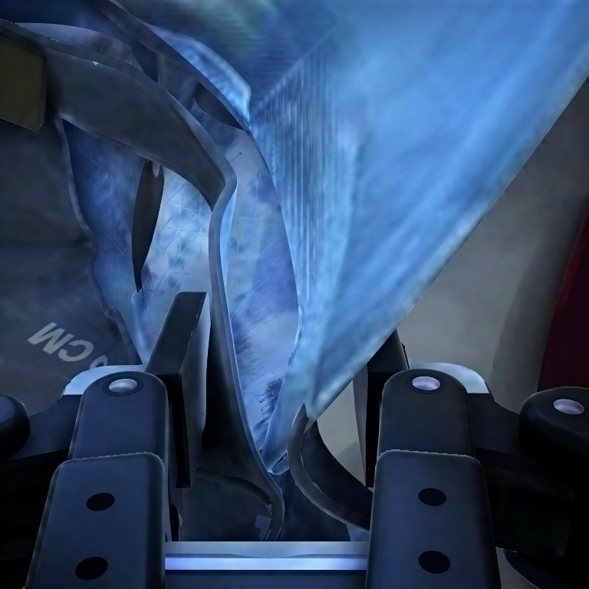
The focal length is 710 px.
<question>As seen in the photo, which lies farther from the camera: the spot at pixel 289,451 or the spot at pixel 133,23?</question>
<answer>The spot at pixel 133,23.</answer>
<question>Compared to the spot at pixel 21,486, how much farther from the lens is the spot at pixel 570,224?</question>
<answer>100 mm.</answer>
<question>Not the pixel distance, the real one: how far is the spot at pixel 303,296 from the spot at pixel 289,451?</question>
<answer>27 mm.</answer>
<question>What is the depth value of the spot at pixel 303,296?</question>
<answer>122 mm.</answer>
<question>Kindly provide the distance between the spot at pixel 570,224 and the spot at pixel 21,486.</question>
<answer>157 mm.</answer>
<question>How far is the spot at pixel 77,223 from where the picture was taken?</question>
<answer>174 mm.</answer>
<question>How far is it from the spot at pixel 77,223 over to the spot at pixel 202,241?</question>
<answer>31 mm.</answer>
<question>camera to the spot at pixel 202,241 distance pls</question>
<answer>178 mm.</answer>
